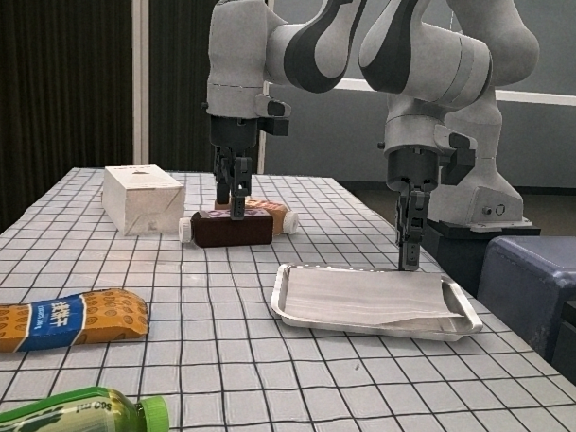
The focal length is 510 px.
| 3D dist the surface at column 222, row 181 to the dark purple juice bottle located at column 207, row 223 | 0.10 m |
| depth margin the surface at column 448, row 223 over the dark purple juice bottle located at column 207, row 223 | 0.20 m |
| distant one of the white sheet located at column 421, row 299, the white lamp box located at column 131, row 214 | the white lamp box |
| the metal tray located at column 438, row 325 depth | 0.64 m |
| real distance the white lamp box located at column 131, row 214 to the white sheet located at column 421, row 299 | 0.49 m |
| 3D distance between the metal tray located at column 438, row 325 and the surface at column 487, row 156 | 0.49 m |
